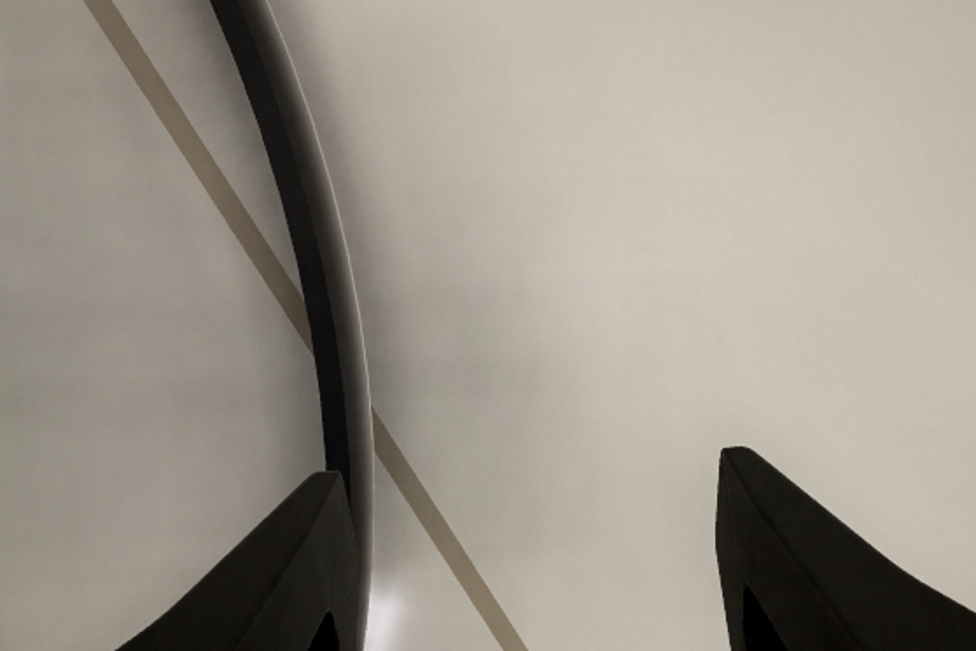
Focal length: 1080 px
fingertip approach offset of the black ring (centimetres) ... 2.4
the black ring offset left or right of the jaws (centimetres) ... 2.4 to the left
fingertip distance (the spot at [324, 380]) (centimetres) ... 3.6
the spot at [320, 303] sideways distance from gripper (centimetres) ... 2.6 to the left
